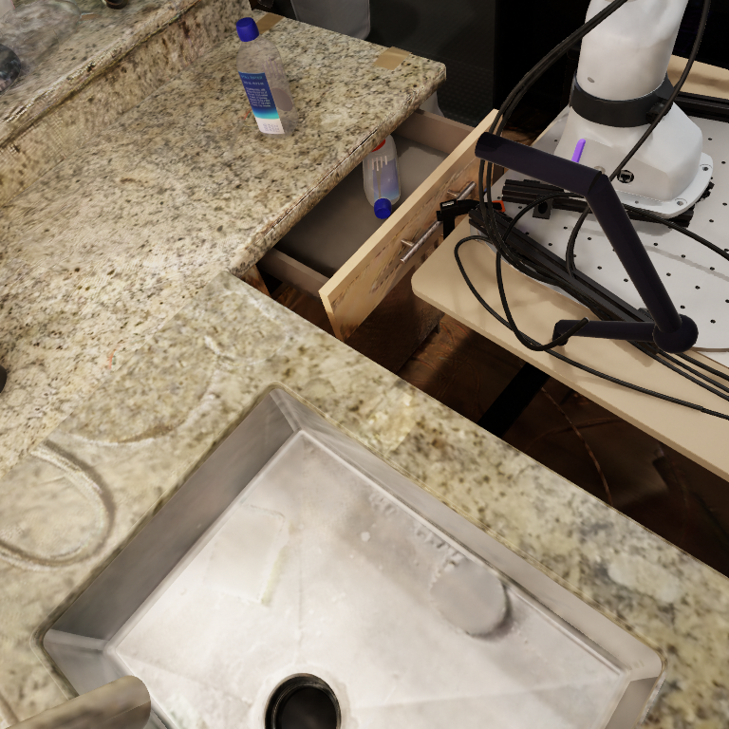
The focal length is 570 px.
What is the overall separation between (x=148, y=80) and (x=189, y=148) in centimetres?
22.5

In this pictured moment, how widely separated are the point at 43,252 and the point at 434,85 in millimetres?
726

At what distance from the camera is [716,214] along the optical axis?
82.1cm

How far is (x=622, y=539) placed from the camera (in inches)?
21.85

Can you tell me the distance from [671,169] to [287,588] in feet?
2.476

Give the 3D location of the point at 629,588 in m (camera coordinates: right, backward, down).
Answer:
(0.249, -0.532, 0.210)

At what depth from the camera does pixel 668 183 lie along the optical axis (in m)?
0.778

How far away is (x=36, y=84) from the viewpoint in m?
0.983

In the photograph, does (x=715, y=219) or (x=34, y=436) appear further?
(x=715, y=219)

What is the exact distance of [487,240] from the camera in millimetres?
854

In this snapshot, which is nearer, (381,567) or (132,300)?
(381,567)

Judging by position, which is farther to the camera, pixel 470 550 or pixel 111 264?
pixel 111 264

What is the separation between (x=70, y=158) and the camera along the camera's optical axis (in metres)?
1.053

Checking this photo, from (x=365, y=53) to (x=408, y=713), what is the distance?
107.0 centimetres

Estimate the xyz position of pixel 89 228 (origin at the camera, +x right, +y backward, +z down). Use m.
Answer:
(-0.454, -0.938, -0.225)

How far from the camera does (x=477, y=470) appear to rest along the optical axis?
61.5 cm

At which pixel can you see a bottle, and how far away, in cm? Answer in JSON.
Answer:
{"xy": [264, 54], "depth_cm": 86.1}

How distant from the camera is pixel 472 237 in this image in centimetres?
86.5
